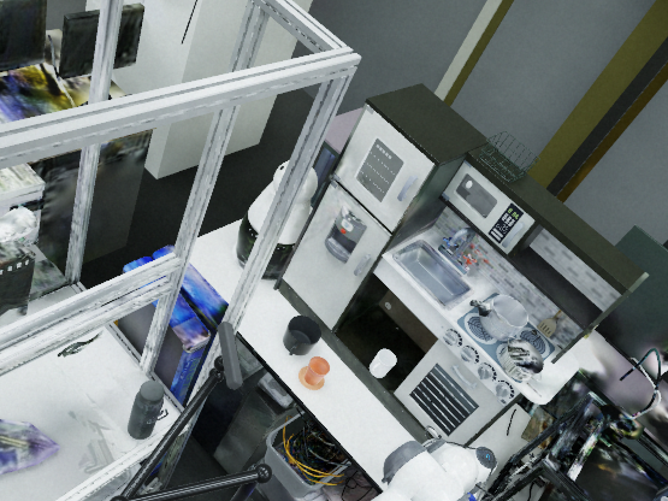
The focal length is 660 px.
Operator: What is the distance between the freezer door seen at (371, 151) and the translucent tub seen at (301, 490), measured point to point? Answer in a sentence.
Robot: The distance of the freezer door seen at (371, 151) from the translucent tub seen at (301, 490) is about 1.22 m.
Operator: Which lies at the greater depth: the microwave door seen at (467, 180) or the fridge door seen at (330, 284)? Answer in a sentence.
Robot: Ranking the microwave door seen at (467, 180) and the fridge door seen at (330, 284) by depth, the farther comes out as the fridge door.
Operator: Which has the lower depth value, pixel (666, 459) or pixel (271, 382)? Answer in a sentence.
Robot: Out of pixel (666, 459) and pixel (271, 382), closest to the camera is pixel (666, 459).
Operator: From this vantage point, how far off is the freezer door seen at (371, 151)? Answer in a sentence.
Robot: The camera depth at the freezer door seen at (371, 151) is 2.02 m.
